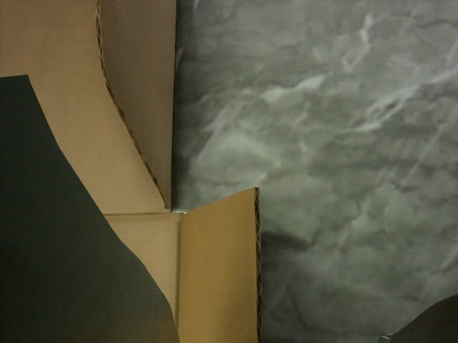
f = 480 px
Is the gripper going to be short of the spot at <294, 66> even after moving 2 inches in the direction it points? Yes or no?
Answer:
Yes.
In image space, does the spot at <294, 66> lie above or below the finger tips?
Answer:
Above.
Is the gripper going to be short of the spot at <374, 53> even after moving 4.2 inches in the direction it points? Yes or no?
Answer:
No.
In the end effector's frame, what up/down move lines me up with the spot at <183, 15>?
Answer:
Up 2.2 inches.
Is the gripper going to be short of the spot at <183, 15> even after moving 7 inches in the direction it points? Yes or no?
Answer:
No.
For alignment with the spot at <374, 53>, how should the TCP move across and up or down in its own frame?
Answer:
Right 1.3 inches and up 1.7 inches.
